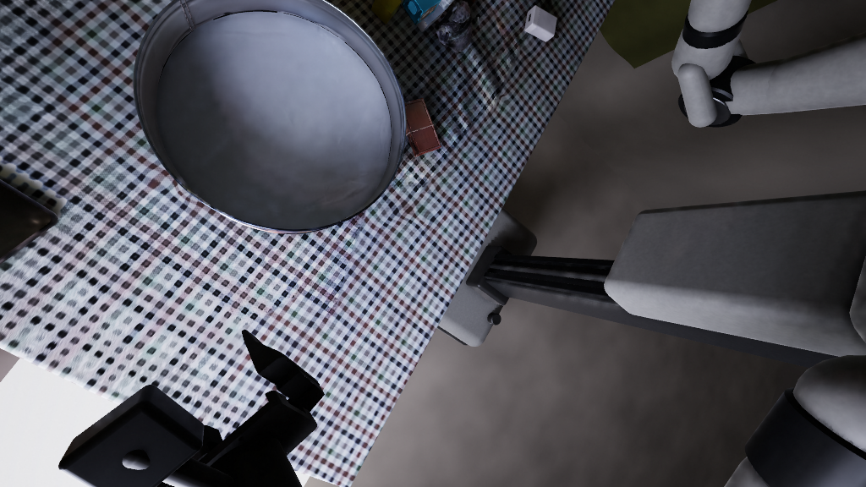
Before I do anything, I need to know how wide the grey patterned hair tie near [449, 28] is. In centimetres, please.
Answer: It measures about 5.3 cm.
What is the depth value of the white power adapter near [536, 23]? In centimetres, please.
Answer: Estimated at 59.2 cm.
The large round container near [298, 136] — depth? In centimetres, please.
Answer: 45.5 cm or so.
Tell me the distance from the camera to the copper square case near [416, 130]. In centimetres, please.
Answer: Its depth is about 51.4 cm.
